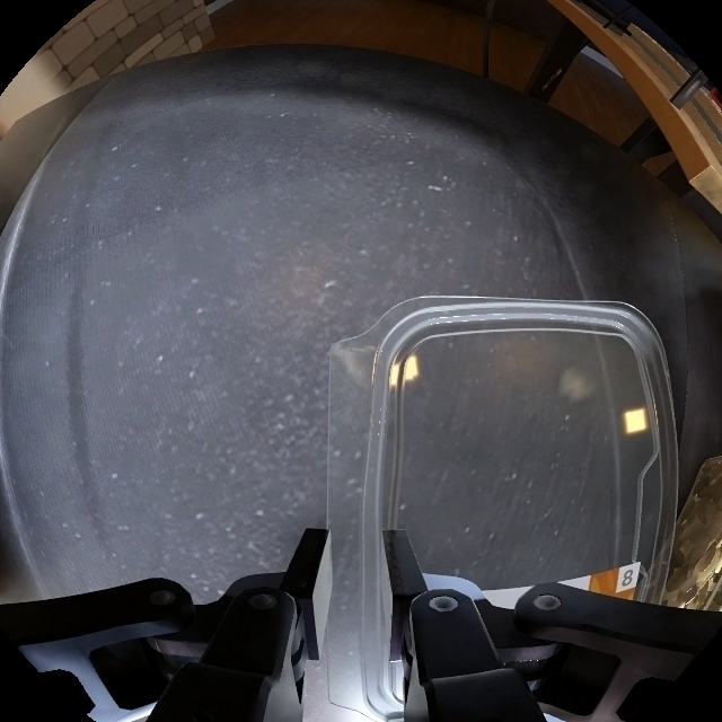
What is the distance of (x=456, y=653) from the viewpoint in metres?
0.028

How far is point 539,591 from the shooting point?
0.039 m

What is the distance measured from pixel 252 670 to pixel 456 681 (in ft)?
0.084

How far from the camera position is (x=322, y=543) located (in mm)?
74

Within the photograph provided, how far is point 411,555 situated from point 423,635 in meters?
0.034

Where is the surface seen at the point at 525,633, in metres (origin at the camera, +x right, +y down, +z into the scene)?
(0.027, 0.046, 0.032)

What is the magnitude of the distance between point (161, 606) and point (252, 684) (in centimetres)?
2.6

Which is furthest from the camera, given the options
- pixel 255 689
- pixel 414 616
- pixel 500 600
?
pixel 500 600

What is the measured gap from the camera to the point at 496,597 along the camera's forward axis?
7.3 cm

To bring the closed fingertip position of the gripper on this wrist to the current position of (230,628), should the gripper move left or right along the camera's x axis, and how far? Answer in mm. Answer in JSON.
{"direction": "left", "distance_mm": 19}

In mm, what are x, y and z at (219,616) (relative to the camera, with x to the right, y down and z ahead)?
(-27, 48, 40)

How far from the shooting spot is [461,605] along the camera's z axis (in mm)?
40

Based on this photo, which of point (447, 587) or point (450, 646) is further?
point (447, 587)

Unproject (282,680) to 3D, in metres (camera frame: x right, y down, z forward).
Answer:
(-0.011, 0.043, 0.025)

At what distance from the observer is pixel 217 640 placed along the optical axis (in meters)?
0.029

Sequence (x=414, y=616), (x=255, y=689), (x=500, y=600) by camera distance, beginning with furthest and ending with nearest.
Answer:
(x=500, y=600), (x=414, y=616), (x=255, y=689)

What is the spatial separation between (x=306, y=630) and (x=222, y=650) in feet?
0.087

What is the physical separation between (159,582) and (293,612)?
0.089 ft

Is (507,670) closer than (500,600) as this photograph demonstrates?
Yes

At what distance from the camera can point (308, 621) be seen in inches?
1.85

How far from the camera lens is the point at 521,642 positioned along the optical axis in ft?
0.103

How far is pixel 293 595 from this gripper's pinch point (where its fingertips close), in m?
0.040

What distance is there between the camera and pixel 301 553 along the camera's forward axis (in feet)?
0.219

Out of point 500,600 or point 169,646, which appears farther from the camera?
point 500,600

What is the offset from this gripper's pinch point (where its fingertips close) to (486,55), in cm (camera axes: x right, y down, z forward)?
(36.0, -93.2, 43.3)

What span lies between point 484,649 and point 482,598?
2.3 cm

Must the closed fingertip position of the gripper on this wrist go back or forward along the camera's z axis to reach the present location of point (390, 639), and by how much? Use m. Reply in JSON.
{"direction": "back", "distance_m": 0.037}
